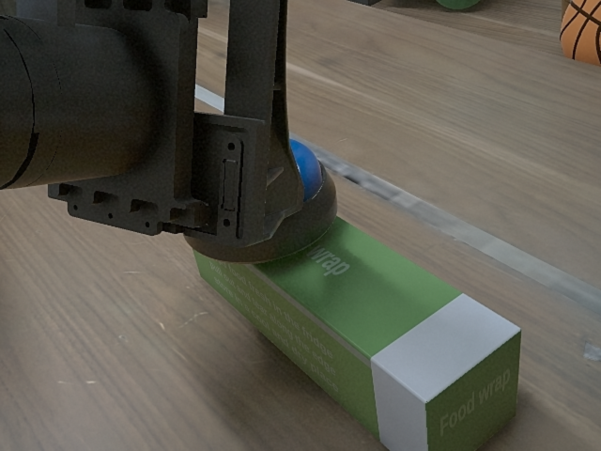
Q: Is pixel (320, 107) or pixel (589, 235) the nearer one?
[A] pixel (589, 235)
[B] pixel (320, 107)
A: A
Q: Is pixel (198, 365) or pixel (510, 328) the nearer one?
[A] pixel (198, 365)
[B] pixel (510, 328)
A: B
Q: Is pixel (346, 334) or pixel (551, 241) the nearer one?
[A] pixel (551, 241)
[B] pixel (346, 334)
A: B
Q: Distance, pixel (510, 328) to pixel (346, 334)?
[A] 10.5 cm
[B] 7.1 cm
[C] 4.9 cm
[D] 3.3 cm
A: B
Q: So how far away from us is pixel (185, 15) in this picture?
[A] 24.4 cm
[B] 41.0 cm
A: A
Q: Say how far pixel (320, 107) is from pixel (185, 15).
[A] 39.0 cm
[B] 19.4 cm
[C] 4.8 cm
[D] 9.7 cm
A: A
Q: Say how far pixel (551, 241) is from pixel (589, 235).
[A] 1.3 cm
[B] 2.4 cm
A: B
